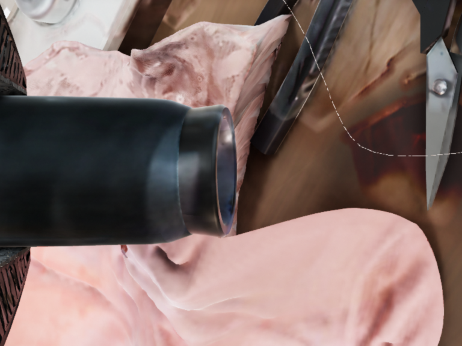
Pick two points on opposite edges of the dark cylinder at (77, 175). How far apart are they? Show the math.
Physical span ≈ 4.1 cm
Opposite edges: (77, 96), (77, 246)
Apparent span = 246 − 96 = 150 px
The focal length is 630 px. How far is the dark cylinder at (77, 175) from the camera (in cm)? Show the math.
Distance from the camera = focal length × physical span ÷ apparent span = 630 × 4.1 ÷ 150 = 17.2 cm
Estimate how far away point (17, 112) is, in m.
0.169
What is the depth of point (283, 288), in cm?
35.7
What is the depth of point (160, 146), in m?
0.160
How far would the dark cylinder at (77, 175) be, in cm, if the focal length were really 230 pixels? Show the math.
Distance from the camera = focal length × physical span ÷ apparent span = 230 × 4.1 ÷ 150 = 6.3 cm
